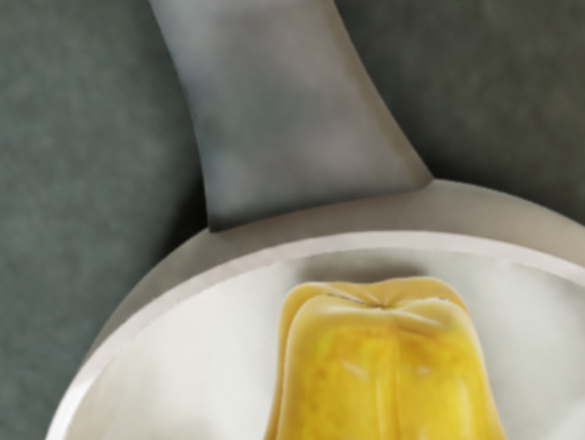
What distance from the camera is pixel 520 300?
14.8 cm

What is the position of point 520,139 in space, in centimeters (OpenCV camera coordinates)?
(4.0, -1.4, 14.0)

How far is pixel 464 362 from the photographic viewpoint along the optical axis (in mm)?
119

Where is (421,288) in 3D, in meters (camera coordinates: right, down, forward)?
(0.022, 0.011, 0.136)

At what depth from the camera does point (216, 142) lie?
11.5 centimetres

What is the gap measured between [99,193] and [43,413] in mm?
50

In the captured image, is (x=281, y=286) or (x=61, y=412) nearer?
(x=61, y=412)

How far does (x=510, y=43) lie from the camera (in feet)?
0.44

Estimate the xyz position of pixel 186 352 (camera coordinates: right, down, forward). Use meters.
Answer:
(-0.020, 0.025, 0.155)

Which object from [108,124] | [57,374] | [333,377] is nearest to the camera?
[333,377]

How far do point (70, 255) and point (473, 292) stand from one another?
0.246 feet

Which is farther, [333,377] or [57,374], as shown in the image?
[57,374]

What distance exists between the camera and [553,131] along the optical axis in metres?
0.14

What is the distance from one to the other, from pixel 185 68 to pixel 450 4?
4.9 cm

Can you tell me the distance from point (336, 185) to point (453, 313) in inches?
1.14

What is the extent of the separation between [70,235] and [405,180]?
0.222 feet

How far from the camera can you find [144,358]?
0.15 metres

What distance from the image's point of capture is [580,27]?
0.433 feet

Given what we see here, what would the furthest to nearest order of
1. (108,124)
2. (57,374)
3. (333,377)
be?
(57,374)
(108,124)
(333,377)

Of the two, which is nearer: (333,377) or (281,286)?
(333,377)

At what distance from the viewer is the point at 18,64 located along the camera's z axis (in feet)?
0.47

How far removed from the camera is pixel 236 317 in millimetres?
153

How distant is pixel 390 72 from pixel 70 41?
54 mm
